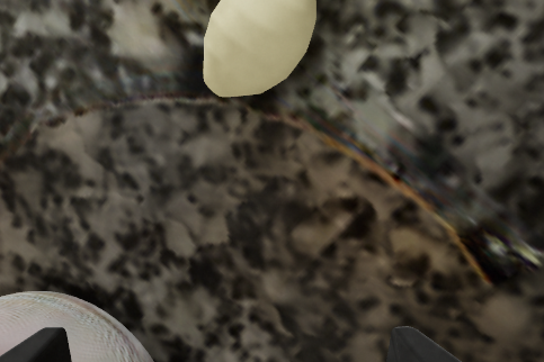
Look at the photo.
How much must you move, and which ways, to put your fingers on the spot at pixel (278, 14)? Reply in plain English. -> 1.0 centimetres to the right, 3.6 centimetres up and 6.9 centimetres forward to reach the spot at pixel (278, 14).
Tell me how much farther the gripper must advance to line up with the spot at pixel (20, 329). Tell me briefly. -> Approximately 5.3 centimetres.
Which side of the fingers is the spot at pixel (20, 329) on, and how far over? Tell me briefly. -> 5.5 centimetres to the left, roughly.
